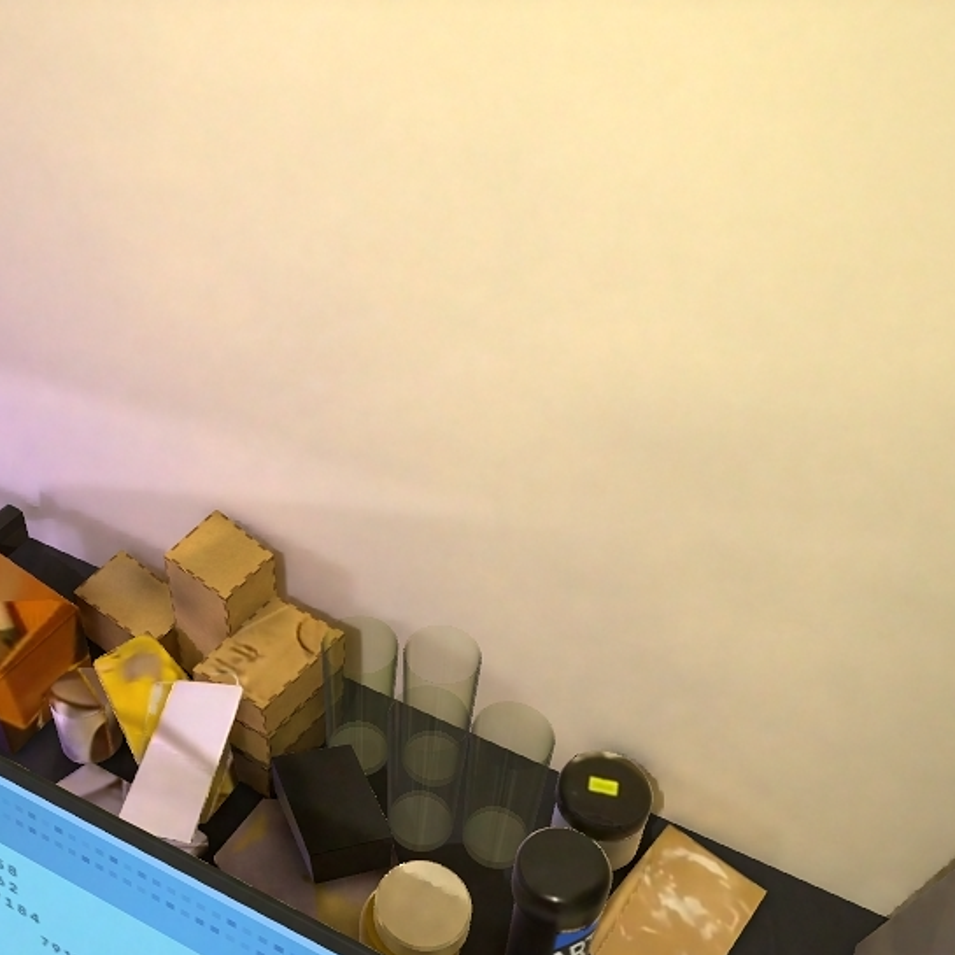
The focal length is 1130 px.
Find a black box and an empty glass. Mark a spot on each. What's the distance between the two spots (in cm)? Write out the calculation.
Black box: pixel (311, 798), depth ≈ 88.6 cm
Empty glass: pixel (431, 742), depth ≈ 89.8 cm
Difference across the image ≈ 10.5 cm
Depth difference = 89.8 - 88.6 = 1.2 cm
Straight-line distance = sqrt(difference across the image^2 + depth difference^2) = sqrt(10.5^2 + 1.2^2) = 10.6 cm
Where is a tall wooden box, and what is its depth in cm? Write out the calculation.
Position in the image: (237, 582)
Opposite edges: (170, 550), (240, 625)
Span in the image = sqrt((240 - 170)^2 + (625 - 550)^2) = 103 px
Real span ≈ 8.8 cm
Distance from the camera = focal length * real span / span in the image = 1130 * 8.8 / 103 = 96.5 cm
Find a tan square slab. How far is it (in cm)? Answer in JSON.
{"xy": [679, 906], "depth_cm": 86.8}
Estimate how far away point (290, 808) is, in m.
0.89
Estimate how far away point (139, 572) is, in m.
1.07
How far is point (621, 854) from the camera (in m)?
0.88
